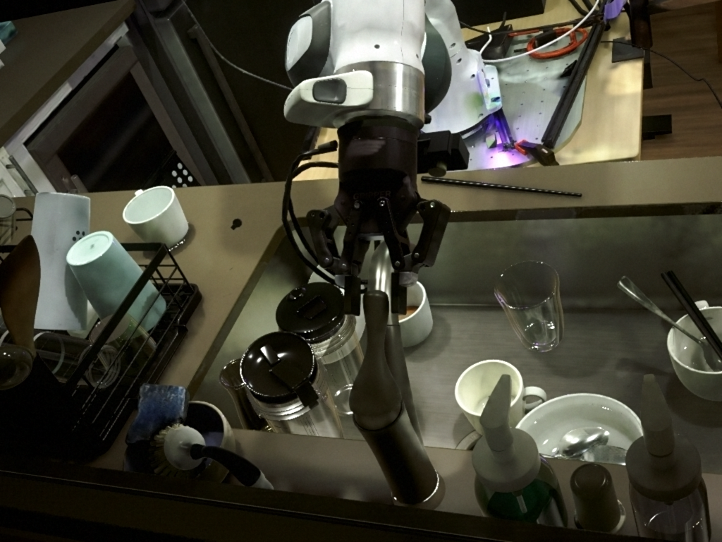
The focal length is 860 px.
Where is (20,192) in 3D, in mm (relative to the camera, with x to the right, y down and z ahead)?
(-825, -190, 2083)

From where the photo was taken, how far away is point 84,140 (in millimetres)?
2287

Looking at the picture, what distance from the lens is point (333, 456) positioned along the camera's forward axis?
958 mm

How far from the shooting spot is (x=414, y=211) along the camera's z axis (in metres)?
0.791

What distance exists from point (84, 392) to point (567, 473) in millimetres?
650

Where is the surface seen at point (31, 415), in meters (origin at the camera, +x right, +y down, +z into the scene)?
(-0.417, 0.182, 1.089)

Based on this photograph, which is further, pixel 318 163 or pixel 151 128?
pixel 151 128

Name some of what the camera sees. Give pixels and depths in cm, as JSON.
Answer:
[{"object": "brown wooden spatula", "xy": [20, 308], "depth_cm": 97.2}, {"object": "clear glass", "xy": [532, 322], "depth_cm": 116.2}, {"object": "soap dispenser", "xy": [654, 473], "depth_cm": 69.2}, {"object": "white cup", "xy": [144, 214], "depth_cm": 134.7}, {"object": "dish brush", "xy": [193, 453], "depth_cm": 95.6}, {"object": "black dish rack", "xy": [118, 405], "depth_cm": 113.2}]

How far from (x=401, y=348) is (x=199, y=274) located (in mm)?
540

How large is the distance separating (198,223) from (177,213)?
5.6 centimetres

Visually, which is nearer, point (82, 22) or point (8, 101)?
point (8, 101)

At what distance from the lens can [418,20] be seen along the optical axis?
806mm

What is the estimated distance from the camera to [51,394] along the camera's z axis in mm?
1022

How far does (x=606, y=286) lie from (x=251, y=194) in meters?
0.584

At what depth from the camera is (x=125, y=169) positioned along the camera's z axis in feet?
7.968

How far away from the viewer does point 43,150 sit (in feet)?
7.080

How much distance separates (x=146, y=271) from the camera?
3.740ft

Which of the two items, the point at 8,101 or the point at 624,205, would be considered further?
the point at 8,101
